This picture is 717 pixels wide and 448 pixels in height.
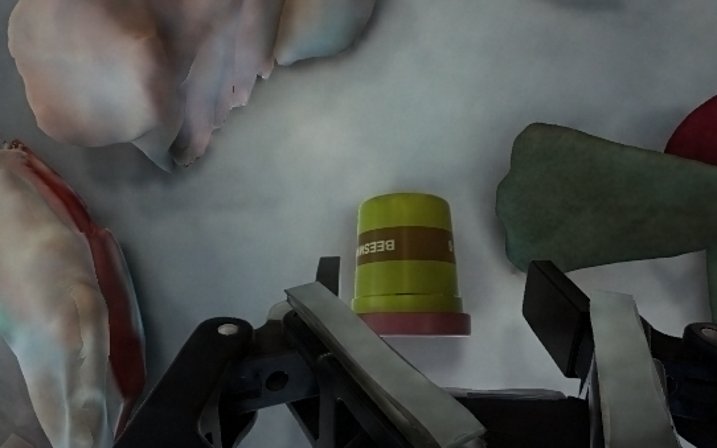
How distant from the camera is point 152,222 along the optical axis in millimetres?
224

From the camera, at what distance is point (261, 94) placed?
23.3cm

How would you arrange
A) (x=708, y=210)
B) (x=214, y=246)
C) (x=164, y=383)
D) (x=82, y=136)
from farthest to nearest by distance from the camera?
(x=214, y=246) → (x=82, y=136) → (x=708, y=210) → (x=164, y=383)

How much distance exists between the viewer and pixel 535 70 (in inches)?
9.32

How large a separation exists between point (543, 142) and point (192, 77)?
6.00 inches

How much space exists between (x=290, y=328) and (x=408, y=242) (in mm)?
80

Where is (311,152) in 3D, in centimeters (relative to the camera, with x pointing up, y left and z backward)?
(3.4, 2.3, -23.0)

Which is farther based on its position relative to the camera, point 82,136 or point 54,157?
point 54,157

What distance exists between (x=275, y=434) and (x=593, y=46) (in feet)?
0.776

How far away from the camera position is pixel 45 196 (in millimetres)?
188

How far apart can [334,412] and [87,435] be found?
10.2cm

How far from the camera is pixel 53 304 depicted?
0.535ft

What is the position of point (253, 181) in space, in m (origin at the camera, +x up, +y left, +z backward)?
(0.020, 0.050, -0.227)

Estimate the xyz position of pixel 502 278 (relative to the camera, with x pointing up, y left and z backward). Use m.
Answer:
(-0.025, -0.066, -0.223)

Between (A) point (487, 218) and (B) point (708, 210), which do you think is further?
(A) point (487, 218)

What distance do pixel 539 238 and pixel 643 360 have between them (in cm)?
11.7

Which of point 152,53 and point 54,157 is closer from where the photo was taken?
point 152,53

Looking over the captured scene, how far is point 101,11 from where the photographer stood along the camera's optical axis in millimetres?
170

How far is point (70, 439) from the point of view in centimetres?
14.8

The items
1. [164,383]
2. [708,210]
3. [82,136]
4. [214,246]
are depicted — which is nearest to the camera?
[164,383]

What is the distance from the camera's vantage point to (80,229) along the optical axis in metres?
0.190

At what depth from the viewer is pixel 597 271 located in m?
0.224

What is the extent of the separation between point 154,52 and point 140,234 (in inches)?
3.47
